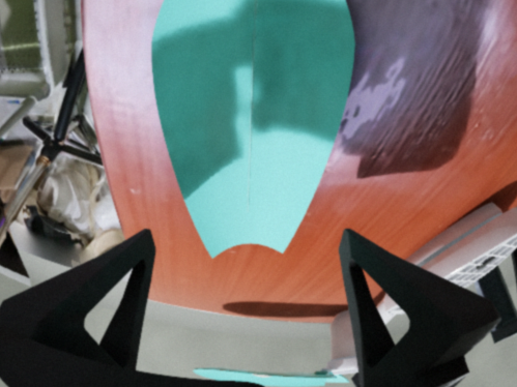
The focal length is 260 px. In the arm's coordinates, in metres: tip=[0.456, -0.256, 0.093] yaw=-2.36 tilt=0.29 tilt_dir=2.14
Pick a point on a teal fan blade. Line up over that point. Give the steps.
Teal fan blade: pixel (220, 376)
Where the gripper would land: (251, 181)
Offset right in the picture ≈ -0.033 m
Offset up in the picture ≈ -0.289 m
Picture right, in the arm's axes = (cos(yaw), sin(yaw)) = (cos(-2.36), sin(-2.36)) = (-0.710, -0.704)
Picture up, in the arm's axes = (-sin(yaw), cos(yaw)) = (0.704, -0.710)
Move = offset right × picture right + offset up × picture up = -0.033 × (-0.710, -0.704) + (-0.289) × (0.704, -0.710) = (-0.180, 0.228) m
Target = tip + move = (0.456, -0.256) + (-0.180, 0.228) = (0.276, -0.028) m
Length of the move = √((-0.180)² + 0.228²) = 0.290 m
Lined up before moving (within 0.02 m)? 0.290 ≥ 0.02, so no
